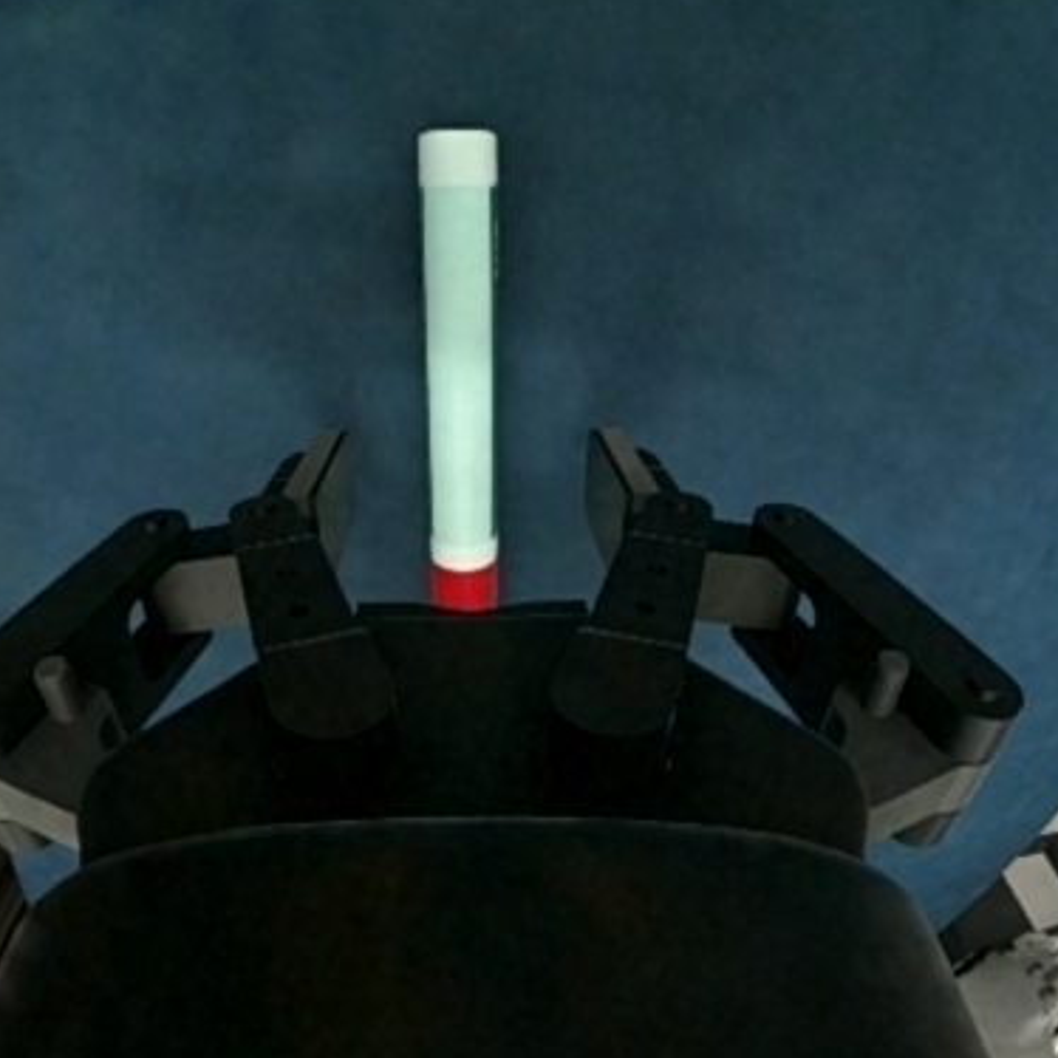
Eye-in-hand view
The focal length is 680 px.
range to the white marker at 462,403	0.15 meters
